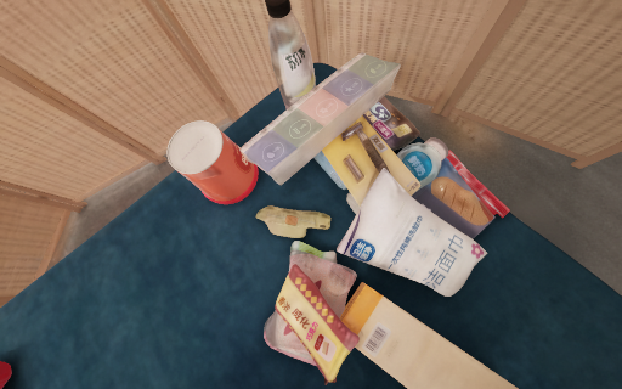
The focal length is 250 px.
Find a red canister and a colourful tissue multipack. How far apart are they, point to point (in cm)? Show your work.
Red canister: pixel (219, 164), depth ≈ 36.3 cm
Colourful tissue multipack: pixel (284, 161), depth ≈ 35.1 cm
Gap across the image ≈ 9.6 cm
Depth gap = 36.3 - 35.1 = 1.2 cm
Total distance = √(gap across the image² + depth gap²) = √(9.6² + 1.2²) = 9.7 cm
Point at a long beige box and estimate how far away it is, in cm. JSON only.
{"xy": [433, 356], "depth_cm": 29.6}
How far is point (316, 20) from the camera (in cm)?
106.2
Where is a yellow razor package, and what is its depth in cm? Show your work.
Pixel: (354, 144)
Edges: (347, 188), (392, 150)
Size in the image = √((392 - 347)² + (188 - 150)²) = 59 px
True size ≈ 9.1 cm
Depth = focal length × true size / size in the image = 250 × 9.1 / 59 = 38.6 cm
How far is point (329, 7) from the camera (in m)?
0.991
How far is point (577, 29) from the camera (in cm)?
72.8
